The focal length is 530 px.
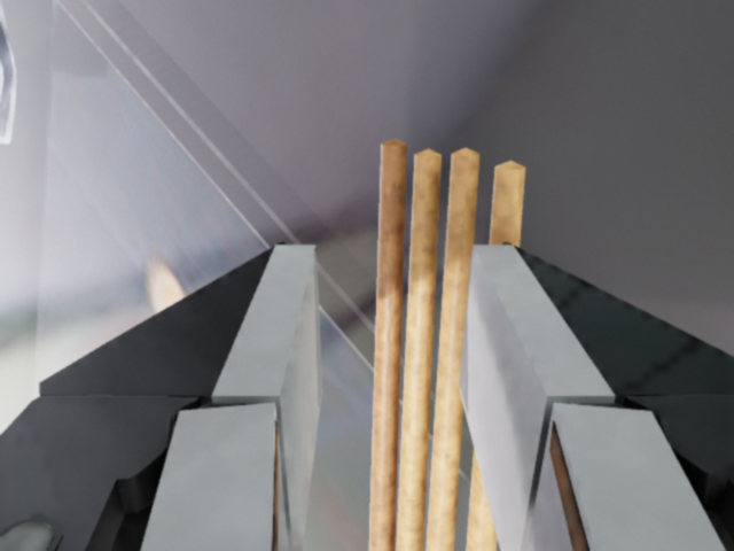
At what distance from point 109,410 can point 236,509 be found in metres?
0.017

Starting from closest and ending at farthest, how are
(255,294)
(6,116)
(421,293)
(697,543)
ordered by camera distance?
(697,543) → (255,294) → (421,293) → (6,116)

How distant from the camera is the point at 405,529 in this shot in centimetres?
11.6

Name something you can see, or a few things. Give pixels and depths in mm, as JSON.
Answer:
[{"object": "thin wooden stick", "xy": [379, 510], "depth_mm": 120}]

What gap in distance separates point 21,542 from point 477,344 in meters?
0.057

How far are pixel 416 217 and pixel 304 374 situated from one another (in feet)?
0.124

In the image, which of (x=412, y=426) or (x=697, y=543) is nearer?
(x=697, y=543)

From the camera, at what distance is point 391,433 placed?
4.43 inches

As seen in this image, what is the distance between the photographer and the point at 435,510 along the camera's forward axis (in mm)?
107

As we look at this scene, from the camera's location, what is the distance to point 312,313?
0.075 m

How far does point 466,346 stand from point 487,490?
0.075 feet

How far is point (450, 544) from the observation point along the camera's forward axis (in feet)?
0.362

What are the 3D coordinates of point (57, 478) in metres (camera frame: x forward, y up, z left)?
(0.039, -0.015, 0.023)

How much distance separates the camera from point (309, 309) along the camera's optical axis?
0.071 meters

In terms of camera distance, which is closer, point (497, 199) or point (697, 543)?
point (697, 543)

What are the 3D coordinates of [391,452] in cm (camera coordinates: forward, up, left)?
(11.4, -3.8, -0.5)

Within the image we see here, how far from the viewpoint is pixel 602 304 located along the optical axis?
63 millimetres

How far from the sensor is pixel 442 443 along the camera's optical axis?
0.101 meters
